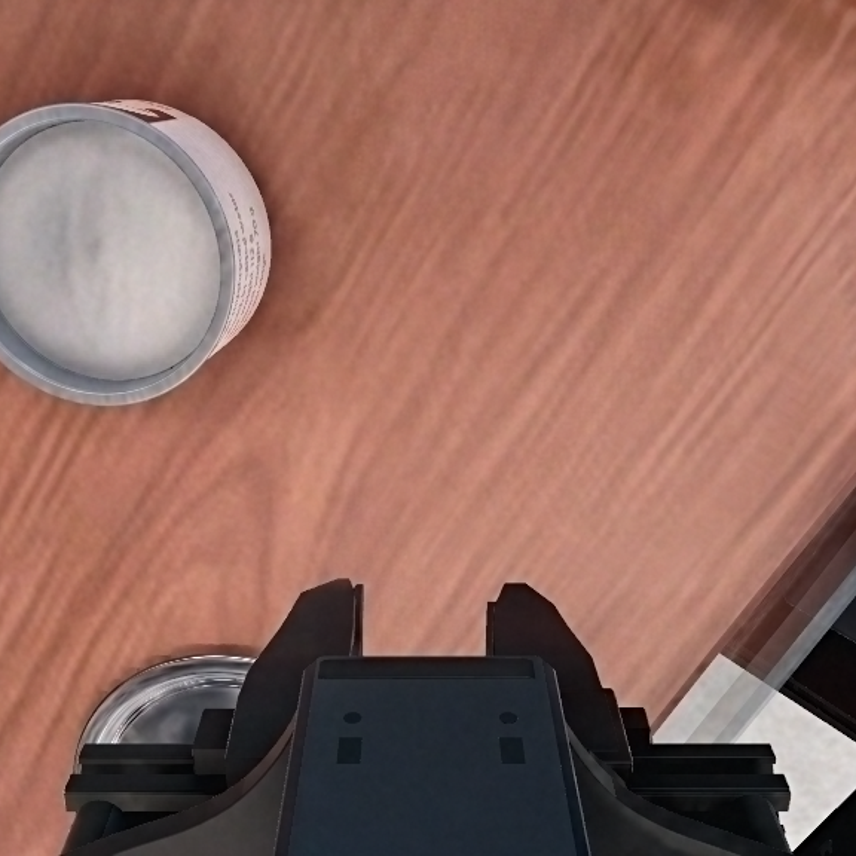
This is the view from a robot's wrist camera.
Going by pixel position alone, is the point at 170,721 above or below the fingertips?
below
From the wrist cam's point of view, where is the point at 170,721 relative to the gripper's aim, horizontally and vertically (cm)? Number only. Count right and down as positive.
-7.1, +8.8
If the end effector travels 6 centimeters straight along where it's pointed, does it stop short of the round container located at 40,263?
yes
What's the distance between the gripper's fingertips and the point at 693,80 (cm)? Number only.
13.6
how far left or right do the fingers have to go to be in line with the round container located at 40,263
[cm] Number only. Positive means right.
-8.7
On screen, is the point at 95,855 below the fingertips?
yes
